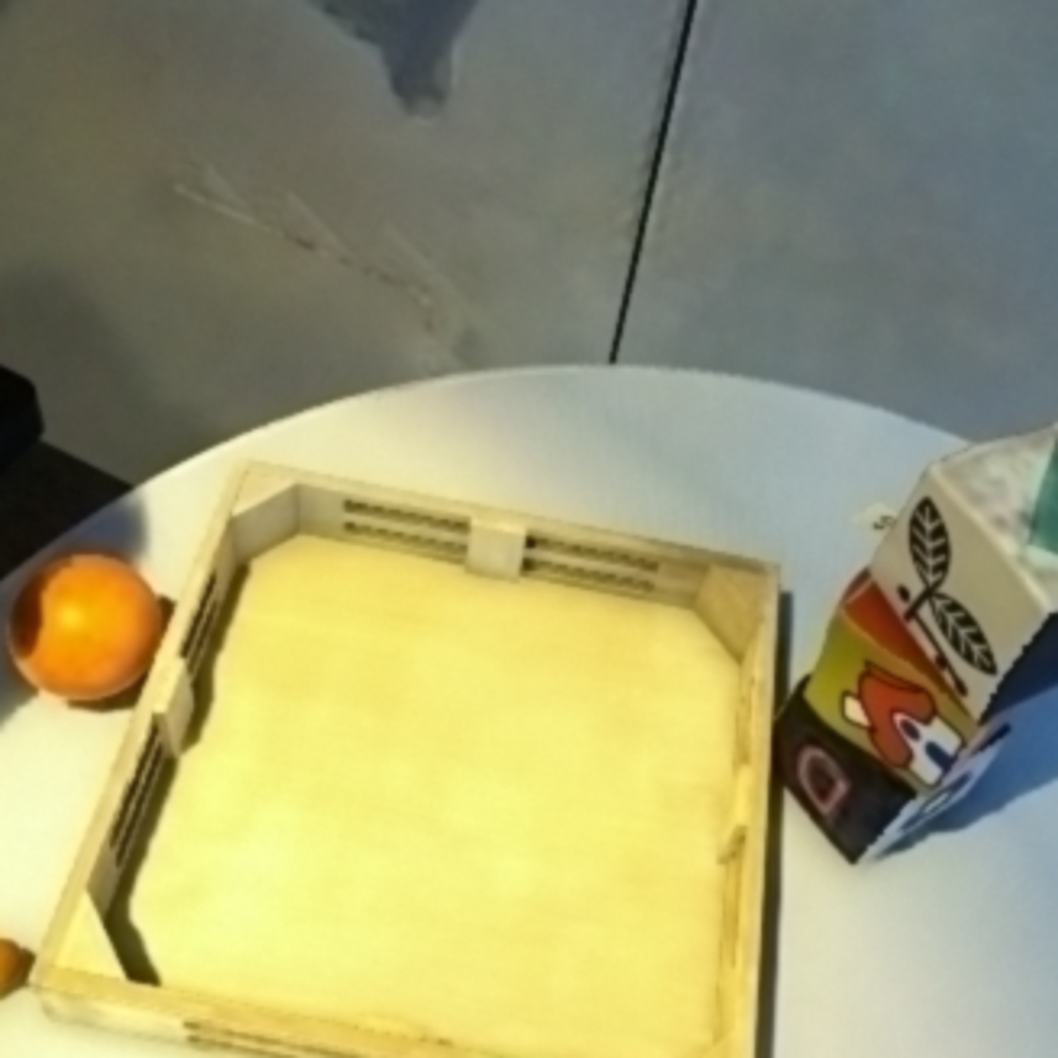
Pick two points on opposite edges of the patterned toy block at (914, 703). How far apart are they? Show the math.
Actual size ≈ 8.0 cm
Edges: (826, 629), (973, 752)
Size in pixels = √((973 - 826)² + (752 - 629)²) = 192 px
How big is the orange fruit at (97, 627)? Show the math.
Actual size ≈ 7.1 cm
Edges: (6, 627), (160, 627)
Size in pixels = 160 - 6 = 154 px
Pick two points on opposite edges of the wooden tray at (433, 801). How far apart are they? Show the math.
Actual size ≈ 30.0 cm
Edges: (126, 734), (764, 863)
Size in pixels = √((764 - 126)² + (863 - 734)²) = 651 px
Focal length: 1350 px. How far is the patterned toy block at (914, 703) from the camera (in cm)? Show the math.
Depth = focal length × actual size / size in pixels = 1350 × 8.0 / 192 = 56.2 cm
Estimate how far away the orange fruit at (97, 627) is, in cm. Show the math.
Depth = focal length × actual size / size in pixels = 1350 × 7.1 / 154 = 62.2 cm
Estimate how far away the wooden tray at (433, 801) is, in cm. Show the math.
Depth = focal length × actual size / size in pixels = 1350 × 30.0 / 651 = 62.2 cm
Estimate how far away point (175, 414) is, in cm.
187.1
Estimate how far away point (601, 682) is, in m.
0.719
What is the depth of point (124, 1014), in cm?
55.9
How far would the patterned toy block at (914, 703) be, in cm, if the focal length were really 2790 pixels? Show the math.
Depth = focal length × actual size / size in pixels = 2790 × 8.0 / 192 = 116.2 cm
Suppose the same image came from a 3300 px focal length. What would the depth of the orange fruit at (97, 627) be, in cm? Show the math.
Depth = focal length × actual size / size in pixels = 3300 × 7.1 / 154 = 152.1 cm
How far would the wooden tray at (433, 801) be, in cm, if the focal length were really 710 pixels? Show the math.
Depth = focal length × actual size / size in pixels = 710 × 30.0 / 651 = 32.7 cm
